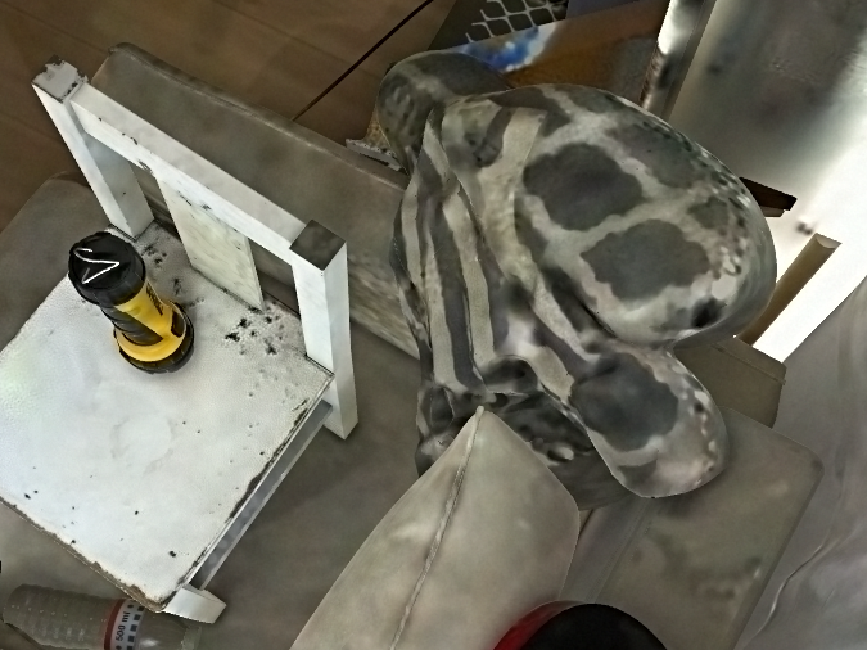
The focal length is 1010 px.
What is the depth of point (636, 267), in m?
0.839
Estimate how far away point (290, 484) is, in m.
1.199
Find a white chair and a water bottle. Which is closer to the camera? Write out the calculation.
White chair: at (161, 526), depth ≈ 89.4 cm
Water bottle: at (70, 617), depth ≈ 109.3 cm
Depths: 89.4 < 109.3
Closer to the camera: white chair
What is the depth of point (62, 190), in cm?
128.5
